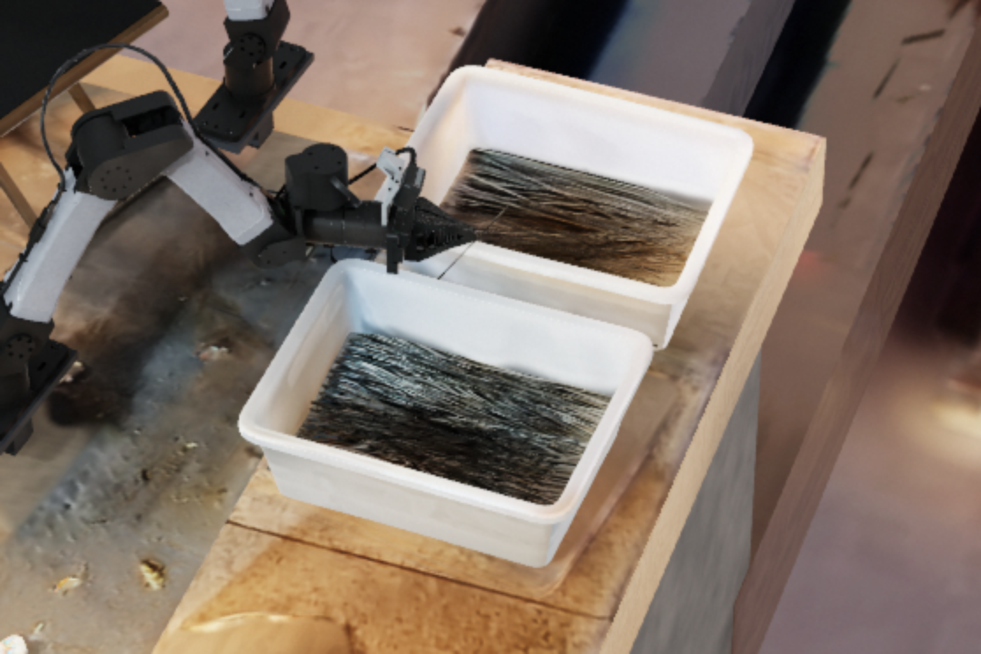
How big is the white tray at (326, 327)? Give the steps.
Real size ≈ 41.1 cm
Edge pixels: (274, 360), (606, 455)
Size in pixels = √((606 − 274)² + (455 − 360)²) = 345 px
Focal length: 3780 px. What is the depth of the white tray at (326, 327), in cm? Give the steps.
Distance from the camera = focal length × real size / size in pixels = 3780 × 41.1 / 345 = 450.3 cm
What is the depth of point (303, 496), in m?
4.388
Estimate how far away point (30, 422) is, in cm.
455.6
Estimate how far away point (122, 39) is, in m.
4.739
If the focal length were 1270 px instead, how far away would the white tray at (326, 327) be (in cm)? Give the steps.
Distance from the camera = focal length × real size / size in pixels = 1270 × 41.1 / 345 = 151.3 cm
